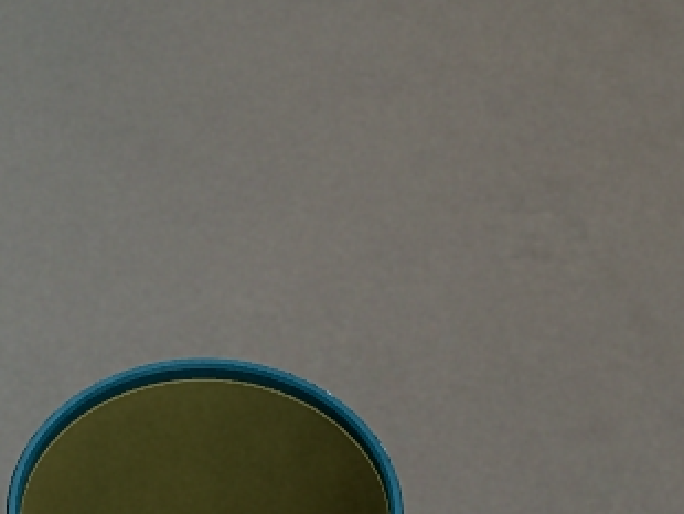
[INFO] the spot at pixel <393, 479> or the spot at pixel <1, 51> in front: the spot at pixel <393, 479>
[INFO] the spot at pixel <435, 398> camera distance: 1.166 m
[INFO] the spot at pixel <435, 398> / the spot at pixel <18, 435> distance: 0.102 m
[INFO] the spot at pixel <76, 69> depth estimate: 1.234 m
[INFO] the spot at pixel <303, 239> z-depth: 1.198 m
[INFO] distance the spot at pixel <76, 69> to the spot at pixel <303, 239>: 0.082 m
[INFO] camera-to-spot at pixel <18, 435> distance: 1.153 m
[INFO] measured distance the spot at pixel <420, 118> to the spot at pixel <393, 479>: 0.220 m
